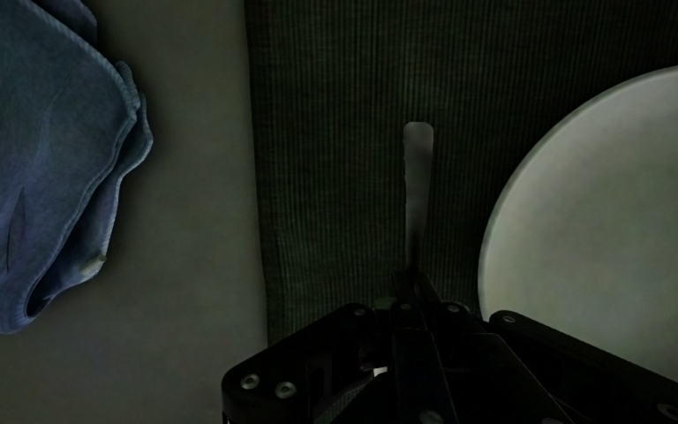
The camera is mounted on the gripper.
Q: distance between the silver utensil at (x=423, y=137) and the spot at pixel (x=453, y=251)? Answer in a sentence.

The real-world distance between the silver utensil at (x=423, y=137) and the spot at pixel (x=453, y=251) is approximately 0.075 m.

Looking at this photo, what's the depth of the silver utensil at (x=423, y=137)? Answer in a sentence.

The silver utensil at (x=423, y=137) appears at a camera distance of 0.154 m.

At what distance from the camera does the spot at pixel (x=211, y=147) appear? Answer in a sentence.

The spot at pixel (x=211, y=147) is at a depth of 0.178 m.

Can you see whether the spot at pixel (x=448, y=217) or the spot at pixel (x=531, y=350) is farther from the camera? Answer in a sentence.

Comparing the spot at pixel (x=531, y=350) and the spot at pixel (x=448, y=217), the more distant object is the spot at pixel (x=448, y=217).

